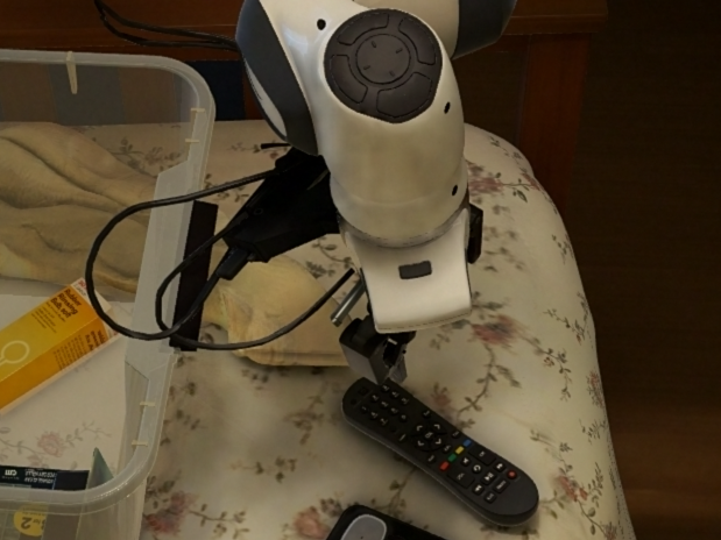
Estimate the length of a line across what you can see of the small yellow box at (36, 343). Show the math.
Real size ≈ 5.6 cm
Edges: (20, 317), (56, 373)
Apparent size = √((56 - 20)² + (373 - 317)²) = 67 px
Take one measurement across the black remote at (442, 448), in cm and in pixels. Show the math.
Real size ≈ 4.4 cm
Edges: (426, 472), (457, 428)
Apparent size = √((457 - 426)² + (472 - 428)²) = 54 px
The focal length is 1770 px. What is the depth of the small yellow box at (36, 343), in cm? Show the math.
Depth = focal length × real size / apparent size = 1770 × 5.6 / 67 = 147.9 cm
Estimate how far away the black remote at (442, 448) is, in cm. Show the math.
Depth = focal length × real size / apparent size = 1770 × 4.4 / 54 = 144.2 cm
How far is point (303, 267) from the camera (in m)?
1.492
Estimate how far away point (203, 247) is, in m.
1.176
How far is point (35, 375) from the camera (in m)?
1.482
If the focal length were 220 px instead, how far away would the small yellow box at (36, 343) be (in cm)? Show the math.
Depth = focal length × real size / apparent size = 220 × 5.6 / 67 = 18.4 cm
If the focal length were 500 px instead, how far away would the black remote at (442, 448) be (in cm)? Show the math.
Depth = focal length × real size / apparent size = 500 × 4.4 / 54 = 40.7 cm
